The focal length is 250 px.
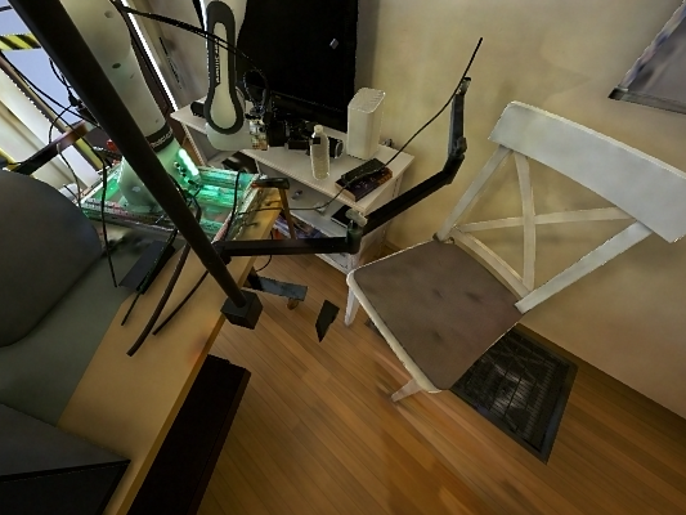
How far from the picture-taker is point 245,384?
0.951 metres

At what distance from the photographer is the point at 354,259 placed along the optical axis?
118.2cm

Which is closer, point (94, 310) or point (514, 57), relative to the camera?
point (94, 310)

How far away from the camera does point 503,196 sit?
0.979 metres

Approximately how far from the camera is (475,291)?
0.878 meters

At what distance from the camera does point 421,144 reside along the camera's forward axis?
1029mm

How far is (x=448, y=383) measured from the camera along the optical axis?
71.4 centimetres

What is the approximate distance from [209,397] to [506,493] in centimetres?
111.2

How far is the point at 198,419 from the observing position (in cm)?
82.3

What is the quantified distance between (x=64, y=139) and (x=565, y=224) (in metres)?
1.484

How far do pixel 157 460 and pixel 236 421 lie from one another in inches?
12.16

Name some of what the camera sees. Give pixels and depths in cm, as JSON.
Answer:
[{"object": "seat cushion", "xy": [445, 310], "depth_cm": 83.3}, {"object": "white chair", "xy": [673, 215], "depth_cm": 55.3}, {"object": "book", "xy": [372, 186], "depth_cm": 90.9}, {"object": "white router", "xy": [359, 128], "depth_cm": 92.6}]

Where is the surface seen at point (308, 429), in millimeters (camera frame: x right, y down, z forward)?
(-156, 705, 1028)

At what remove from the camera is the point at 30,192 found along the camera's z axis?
42.2cm

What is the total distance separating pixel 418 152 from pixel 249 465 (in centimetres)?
140.1

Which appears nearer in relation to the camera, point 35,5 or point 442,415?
point 35,5

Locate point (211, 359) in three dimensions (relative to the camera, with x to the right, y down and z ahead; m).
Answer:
(-0.522, 0.399, 0.933)

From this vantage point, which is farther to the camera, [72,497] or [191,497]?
[191,497]
